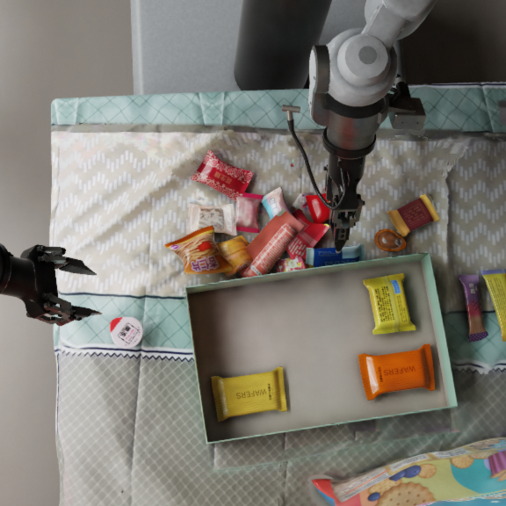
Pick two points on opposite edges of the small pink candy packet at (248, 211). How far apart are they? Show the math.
Physical span ≈ 5.8 cm
Edge pixels: (246, 231), (250, 193)
Span in pixels = √((250 − 246)² + (231 − 193)²) = 38 px
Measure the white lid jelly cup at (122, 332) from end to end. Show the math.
Physical span ≈ 4.6 cm
Edge pixels: (110, 332), (143, 332)
Span in pixels = 143 − 110 = 33 px
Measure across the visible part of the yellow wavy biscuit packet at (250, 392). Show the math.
Physical span ≈ 10.2 cm
Edge pixels: (214, 398), (284, 388)
Span in pixels = √((284 − 214)² + (398 − 388)²) = 71 px
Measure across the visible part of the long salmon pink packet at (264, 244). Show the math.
Physical span ≈ 4.6 cm
Edge pixels: (255, 237), (280, 256)
Span in pixels = √((280 − 255)² + (256 − 237)²) = 31 px
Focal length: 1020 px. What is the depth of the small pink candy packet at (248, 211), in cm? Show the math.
Distance = focal length × physical span / span in pixels = 1020 × 5.8 / 38 = 155.7 cm
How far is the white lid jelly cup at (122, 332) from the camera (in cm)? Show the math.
Distance = focal length × physical span / span in pixels = 1020 × 4.6 / 33 = 142.2 cm
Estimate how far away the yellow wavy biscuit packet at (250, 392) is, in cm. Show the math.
Distance = focal length × physical span / span in pixels = 1020 × 10.2 / 71 = 146.5 cm
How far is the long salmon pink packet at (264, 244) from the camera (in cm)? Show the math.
Distance = focal length × physical span / span in pixels = 1020 × 4.6 / 31 = 151.4 cm
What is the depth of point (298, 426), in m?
1.463
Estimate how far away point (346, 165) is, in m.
1.340
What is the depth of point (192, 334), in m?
1.476
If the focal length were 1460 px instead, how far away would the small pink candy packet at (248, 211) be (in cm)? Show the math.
Distance = focal length × physical span / span in pixels = 1460 × 5.8 / 38 = 222.8 cm
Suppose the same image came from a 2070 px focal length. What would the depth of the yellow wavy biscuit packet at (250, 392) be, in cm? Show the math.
Distance = focal length × physical span / span in pixels = 2070 × 10.2 / 71 = 297.4 cm
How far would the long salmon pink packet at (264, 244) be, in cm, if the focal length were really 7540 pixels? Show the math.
Distance = focal length × physical span / span in pixels = 7540 × 4.6 / 31 = 1118.8 cm
